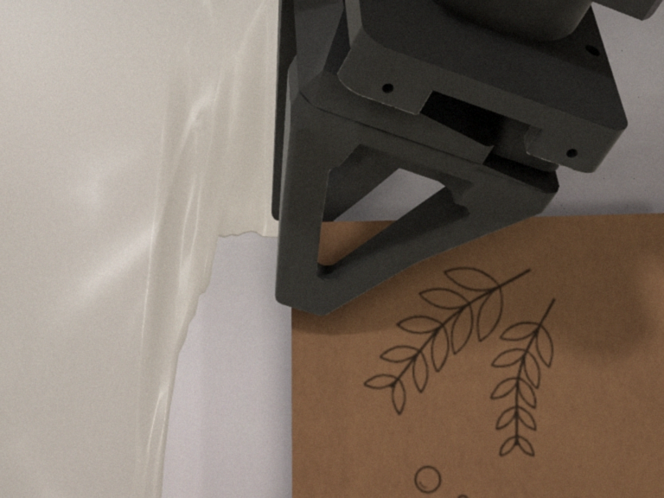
Question: More than 10 inches between the camera and pixel (x=328, y=348)?
A: Yes
B: No
Answer: A

Question: Camera distance of pixel (x=577, y=440)?
A: 4.4 inches
B: 8.8 inches
C: 17.7 inches
Answer: C

Question: Determine whether pixel (x=593, y=438) is positioned at a distance of less than 10 inches from the camera.
A: No
B: Yes
Answer: A

Question: Taking depth into account, what's the distance between pixel (x=576, y=296) and pixel (x=577, y=440)?
A: 2.9 inches
B: 1.5 inches
C: 5.7 inches
Answer: B

Question: How far is pixel (x=456, y=322) from where the picture was taken?
A: 61.0 inches
B: 32.9 inches
C: 17.8 inches
Answer: C

Question: Camera-to-pixel (x=512, y=457) range?
A: 17.6 inches
B: 26.1 inches
Answer: A

